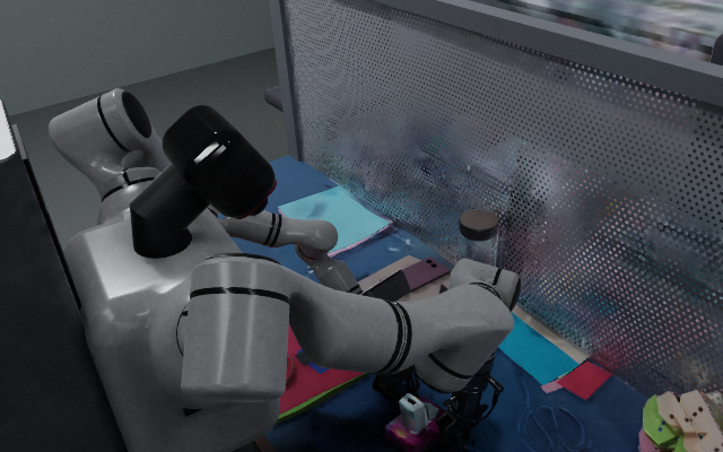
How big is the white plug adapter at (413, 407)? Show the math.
Real size ≈ 6.0 cm
Edges: (412, 394), (416, 431)
Size in the image = sqrt((416 - 412)^2 + (431 - 394)^2) = 37 px
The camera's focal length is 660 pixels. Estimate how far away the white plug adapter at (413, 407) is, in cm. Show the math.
Depth = focal length * real size / size in the image = 660 * 6.0 / 37 = 107.0 cm
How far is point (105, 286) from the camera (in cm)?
66.2
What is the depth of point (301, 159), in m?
1.97
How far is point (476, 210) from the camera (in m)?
1.31
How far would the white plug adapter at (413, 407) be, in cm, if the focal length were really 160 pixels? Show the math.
Depth = focal length * real size / size in the image = 160 * 6.0 / 37 = 25.9 cm
